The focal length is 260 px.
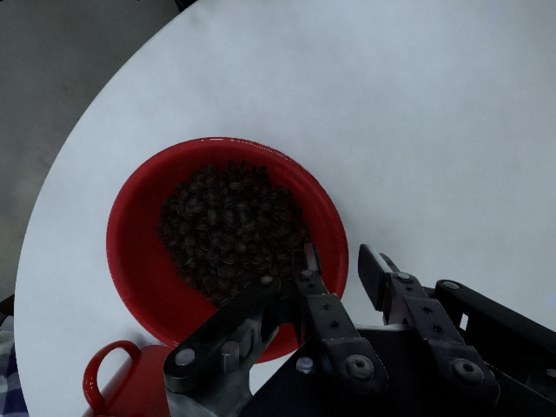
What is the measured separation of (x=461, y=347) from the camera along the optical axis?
7.2 centimetres

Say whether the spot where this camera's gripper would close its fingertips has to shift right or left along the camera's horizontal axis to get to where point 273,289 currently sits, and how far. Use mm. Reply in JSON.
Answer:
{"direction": "left", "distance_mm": 39}

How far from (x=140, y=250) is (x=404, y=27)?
0.26m

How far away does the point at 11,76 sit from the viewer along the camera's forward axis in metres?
0.93

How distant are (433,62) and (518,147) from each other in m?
0.10

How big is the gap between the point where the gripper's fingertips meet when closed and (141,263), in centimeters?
14.5

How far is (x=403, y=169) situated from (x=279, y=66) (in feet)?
0.43

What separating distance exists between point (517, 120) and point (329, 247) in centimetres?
18.0

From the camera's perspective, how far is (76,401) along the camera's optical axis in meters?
0.30

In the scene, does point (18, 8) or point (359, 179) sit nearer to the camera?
point (359, 179)

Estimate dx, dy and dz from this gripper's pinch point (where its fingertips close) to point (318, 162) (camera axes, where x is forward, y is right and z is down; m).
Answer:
(0.054, -0.003, -0.070)

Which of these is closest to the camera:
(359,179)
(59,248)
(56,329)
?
(359,179)

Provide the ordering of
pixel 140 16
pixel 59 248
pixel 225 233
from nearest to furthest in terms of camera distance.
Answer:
pixel 225 233
pixel 59 248
pixel 140 16

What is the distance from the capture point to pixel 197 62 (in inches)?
8.14

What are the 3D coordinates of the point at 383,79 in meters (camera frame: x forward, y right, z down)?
(0.203, 0.081, -0.099)

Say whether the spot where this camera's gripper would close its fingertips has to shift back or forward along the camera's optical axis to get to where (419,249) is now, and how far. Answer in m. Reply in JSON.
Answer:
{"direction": "forward", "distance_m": 0.068}

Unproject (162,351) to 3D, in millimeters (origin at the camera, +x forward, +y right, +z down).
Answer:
(264, -116, 143)

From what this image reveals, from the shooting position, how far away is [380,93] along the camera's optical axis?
206mm

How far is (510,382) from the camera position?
71mm

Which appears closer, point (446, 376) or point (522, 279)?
point (446, 376)

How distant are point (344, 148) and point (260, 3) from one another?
125 mm

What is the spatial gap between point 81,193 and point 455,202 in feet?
1.08

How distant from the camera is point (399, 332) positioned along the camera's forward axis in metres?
0.09

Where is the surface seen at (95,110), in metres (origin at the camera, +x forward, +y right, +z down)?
(0.220, -0.152, -0.081)

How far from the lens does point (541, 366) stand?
82mm

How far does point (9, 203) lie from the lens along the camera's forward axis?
1.05 metres

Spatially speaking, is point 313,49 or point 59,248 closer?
point 313,49
